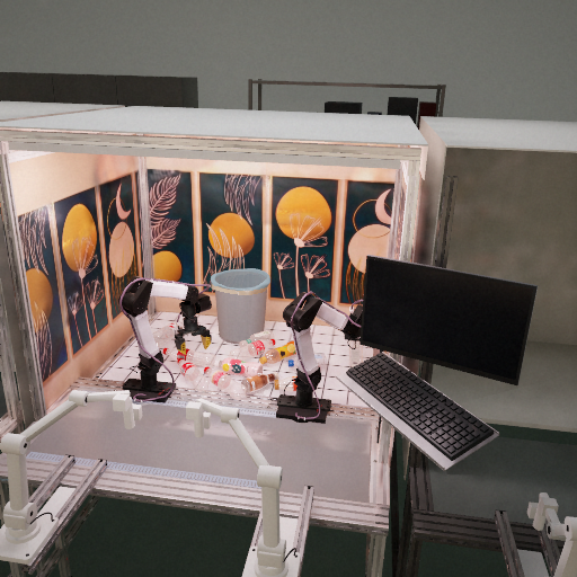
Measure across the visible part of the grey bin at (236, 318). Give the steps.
Physical span ≈ 21.6 cm
Opposite edges: (217, 316), (264, 316)
Span in the image = 264 − 217 = 47 px
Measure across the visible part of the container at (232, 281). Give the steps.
Physical span ≈ 26.7 cm
Opposite edges: (211, 281), (270, 281)
Span in the image = 270 − 211 = 59 px
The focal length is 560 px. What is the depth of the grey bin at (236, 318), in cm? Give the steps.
Depth = focal length × physical span / span in the image = 560 × 21.6 / 47 = 257.4 cm
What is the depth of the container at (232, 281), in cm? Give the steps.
Depth = focal length × physical span / span in the image = 560 × 26.7 / 59 = 253.4 cm
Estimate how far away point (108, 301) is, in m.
2.491
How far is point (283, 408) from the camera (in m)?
2.068
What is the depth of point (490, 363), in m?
1.422
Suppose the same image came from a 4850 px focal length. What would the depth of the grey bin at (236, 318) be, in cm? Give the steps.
Depth = focal length × physical span / span in the image = 4850 × 21.6 / 47 = 2228.9 cm
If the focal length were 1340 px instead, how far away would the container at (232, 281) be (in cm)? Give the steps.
Depth = focal length × physical span / span in the image = 1340 × 26.7 / 59 = 606.4 cm
